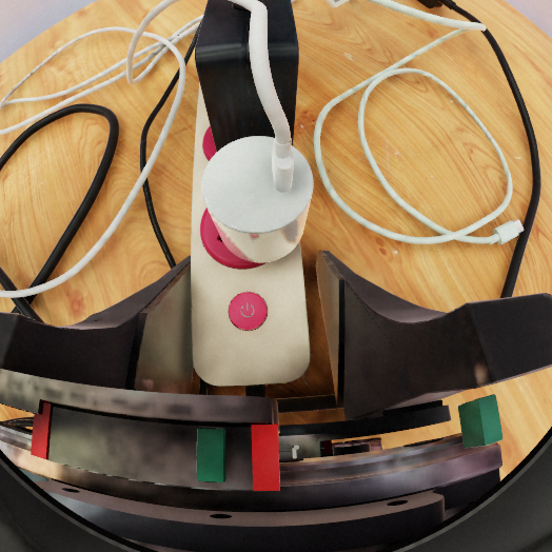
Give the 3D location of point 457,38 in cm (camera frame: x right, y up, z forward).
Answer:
(17.4, 21.8, 21.0)

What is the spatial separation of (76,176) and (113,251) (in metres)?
0.065

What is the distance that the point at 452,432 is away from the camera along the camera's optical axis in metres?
0.137

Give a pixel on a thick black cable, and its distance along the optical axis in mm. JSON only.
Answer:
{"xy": [114, 124], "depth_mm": 174}

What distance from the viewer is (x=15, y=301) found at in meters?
0.135

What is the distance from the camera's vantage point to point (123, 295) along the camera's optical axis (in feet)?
0.508

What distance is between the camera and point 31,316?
0.442 ft

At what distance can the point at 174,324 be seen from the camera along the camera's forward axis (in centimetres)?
11.0

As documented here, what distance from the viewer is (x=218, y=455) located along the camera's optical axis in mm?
29

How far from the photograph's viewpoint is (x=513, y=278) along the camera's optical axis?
5.81 inches

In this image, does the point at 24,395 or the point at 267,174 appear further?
the point at 267,174

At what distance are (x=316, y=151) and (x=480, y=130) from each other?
0.132m

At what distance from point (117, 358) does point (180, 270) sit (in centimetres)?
5.8

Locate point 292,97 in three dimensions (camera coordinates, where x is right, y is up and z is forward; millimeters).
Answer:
(6, 57, 92)

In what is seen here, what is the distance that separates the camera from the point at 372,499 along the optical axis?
0.031m

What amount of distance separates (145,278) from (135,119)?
112mm

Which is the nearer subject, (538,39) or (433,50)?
(433,50)

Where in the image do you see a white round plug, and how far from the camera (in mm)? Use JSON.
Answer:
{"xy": [253, 224], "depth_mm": 92}

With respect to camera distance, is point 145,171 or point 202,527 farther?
point 145,171
